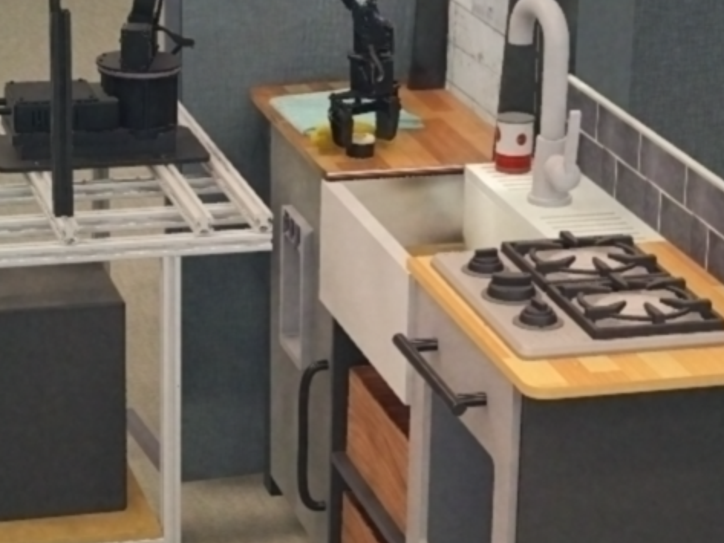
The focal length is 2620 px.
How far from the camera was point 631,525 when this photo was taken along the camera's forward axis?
2445 millimetres

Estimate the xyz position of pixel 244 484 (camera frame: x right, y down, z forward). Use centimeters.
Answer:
(-15.5, 28.0, 344.7)

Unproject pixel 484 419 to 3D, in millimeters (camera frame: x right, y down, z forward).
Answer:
(115, 140, 2468)

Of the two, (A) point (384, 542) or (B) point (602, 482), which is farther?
(A) point (384, 542)

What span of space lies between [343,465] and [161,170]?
40.3 centimetres

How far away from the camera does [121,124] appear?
9.782 feet

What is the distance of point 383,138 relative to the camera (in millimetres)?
3027

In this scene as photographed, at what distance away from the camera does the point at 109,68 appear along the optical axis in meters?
2.96

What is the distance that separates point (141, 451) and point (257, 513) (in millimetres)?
257

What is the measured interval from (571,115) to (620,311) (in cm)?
37.9

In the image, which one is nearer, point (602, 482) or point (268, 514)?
point (602, 482)

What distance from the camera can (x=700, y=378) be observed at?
236.3cm

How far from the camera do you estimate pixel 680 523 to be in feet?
8.07

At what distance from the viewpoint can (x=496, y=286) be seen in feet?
8.24

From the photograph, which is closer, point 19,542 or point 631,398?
point 631,398

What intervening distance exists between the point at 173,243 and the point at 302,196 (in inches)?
15.12

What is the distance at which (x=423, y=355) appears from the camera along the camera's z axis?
104.30 inches

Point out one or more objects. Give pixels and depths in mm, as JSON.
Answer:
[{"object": "tap lever", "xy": [570, 173], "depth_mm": 2798}, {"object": "tap spout", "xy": [551, 94], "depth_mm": 2817}, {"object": "knob", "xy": [482, 262], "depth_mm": 2579}]
